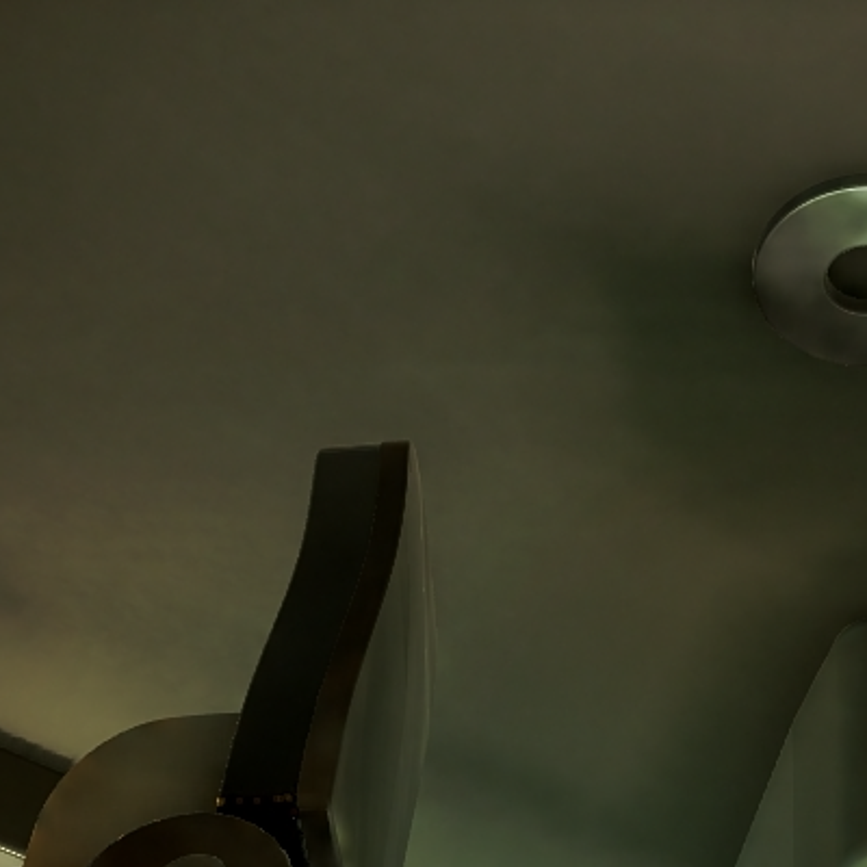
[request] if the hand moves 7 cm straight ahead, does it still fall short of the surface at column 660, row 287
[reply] no
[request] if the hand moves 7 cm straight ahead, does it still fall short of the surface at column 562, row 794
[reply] no
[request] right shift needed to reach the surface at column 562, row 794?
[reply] no
